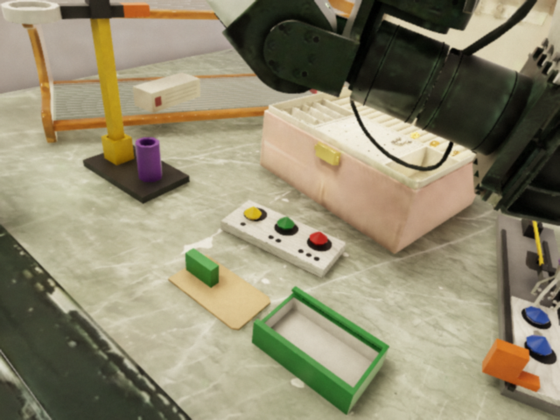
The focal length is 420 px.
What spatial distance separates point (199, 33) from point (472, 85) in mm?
852

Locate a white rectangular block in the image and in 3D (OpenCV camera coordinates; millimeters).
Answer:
(265, 238), at (-15, 29, 429)

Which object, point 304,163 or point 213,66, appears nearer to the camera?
point 304,163

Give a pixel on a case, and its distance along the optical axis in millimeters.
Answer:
[331, 358], 329 millimeters

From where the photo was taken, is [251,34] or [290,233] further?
[290,233]

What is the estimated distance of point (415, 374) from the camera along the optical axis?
0.328 meters

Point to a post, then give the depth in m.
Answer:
(109, 108), 0.490 m

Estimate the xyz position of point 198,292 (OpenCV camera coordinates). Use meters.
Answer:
(-0.073, 0.073, 0.372)

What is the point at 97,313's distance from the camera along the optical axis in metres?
0.347

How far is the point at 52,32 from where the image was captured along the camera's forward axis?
0.742 meters

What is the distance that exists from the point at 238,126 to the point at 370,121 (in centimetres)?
22.9

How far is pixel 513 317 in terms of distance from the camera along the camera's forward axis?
0.366m

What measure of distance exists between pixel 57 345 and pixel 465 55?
0.356 metres

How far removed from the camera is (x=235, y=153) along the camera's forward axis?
0.599 meters

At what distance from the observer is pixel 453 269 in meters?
0.436

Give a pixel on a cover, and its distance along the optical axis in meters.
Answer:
[200, 271], 0.378 meters

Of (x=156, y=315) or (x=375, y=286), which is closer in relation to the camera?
(x=156, y=315)

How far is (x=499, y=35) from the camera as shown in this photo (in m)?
0.260

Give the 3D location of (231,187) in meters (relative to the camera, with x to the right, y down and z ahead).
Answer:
(-0.061, -0.028, 0.524)

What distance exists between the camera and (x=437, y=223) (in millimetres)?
491

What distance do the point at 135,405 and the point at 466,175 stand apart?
0.400 m
